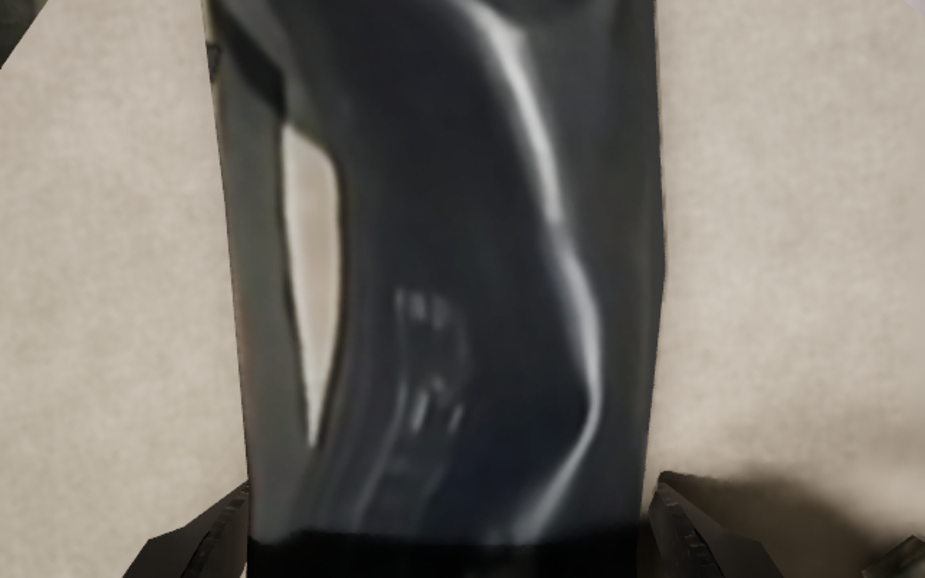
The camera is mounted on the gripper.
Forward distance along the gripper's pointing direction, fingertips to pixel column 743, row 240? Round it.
1 cm
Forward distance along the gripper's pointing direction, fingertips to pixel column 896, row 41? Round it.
2 cm
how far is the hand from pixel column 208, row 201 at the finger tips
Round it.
10 cm
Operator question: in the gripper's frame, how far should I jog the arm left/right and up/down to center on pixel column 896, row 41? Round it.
right: 11 cm, then up: 11 cm
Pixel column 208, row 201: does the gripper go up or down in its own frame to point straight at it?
up
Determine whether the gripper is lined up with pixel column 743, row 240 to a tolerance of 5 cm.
no
